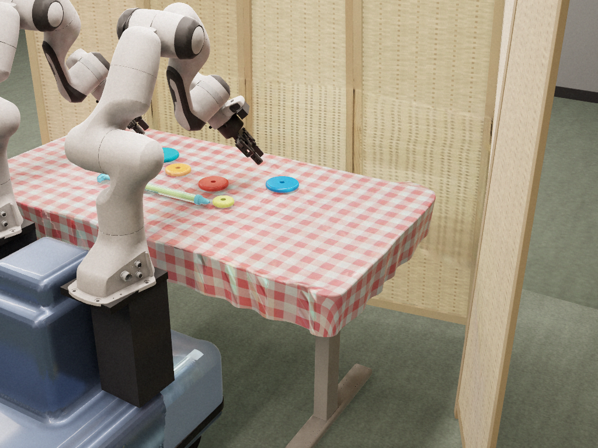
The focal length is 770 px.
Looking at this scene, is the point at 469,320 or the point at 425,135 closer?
the point at 469,320

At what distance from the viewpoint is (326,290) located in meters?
1.926

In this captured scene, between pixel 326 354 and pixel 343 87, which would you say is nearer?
pixel 326 354

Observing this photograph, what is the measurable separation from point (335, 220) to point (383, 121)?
648mm

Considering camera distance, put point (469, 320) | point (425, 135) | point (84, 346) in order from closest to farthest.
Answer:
point (84, 346) < point (469, 320) < point (425, 135)

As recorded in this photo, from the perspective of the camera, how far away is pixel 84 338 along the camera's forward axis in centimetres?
202.9

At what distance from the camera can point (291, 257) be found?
2.075 meters

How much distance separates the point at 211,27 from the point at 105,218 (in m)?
1.459

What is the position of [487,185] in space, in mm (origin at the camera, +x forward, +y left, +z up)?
(2192, -537, 110)

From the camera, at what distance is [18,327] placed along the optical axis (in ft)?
6.275

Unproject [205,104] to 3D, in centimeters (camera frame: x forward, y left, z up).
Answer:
(222.0, 26.8, 34.6)

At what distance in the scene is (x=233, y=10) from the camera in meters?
2.979

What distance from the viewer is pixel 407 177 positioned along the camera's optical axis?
112.09 inches

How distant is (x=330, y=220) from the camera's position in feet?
7.462

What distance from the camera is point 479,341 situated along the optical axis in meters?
2.206

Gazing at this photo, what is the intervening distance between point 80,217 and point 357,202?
83.3cm

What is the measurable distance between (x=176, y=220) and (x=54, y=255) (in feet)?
1.259
